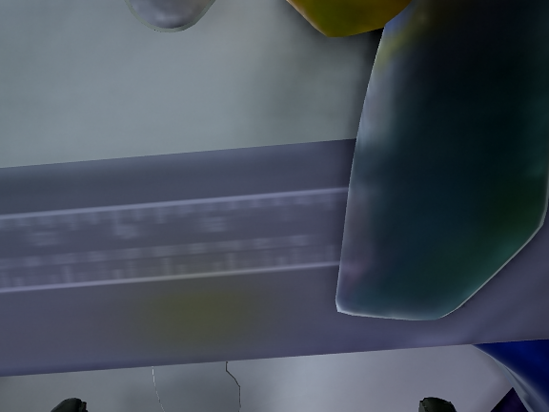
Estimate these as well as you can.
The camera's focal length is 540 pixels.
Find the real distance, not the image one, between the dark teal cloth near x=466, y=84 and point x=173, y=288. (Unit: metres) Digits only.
0.10

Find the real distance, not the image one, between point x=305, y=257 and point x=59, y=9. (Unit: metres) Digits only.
0.10

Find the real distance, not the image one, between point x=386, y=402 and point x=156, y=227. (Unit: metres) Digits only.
0.34

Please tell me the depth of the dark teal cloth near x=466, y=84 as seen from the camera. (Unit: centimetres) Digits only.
14

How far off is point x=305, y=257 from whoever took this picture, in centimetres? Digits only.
16

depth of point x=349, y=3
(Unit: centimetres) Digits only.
14

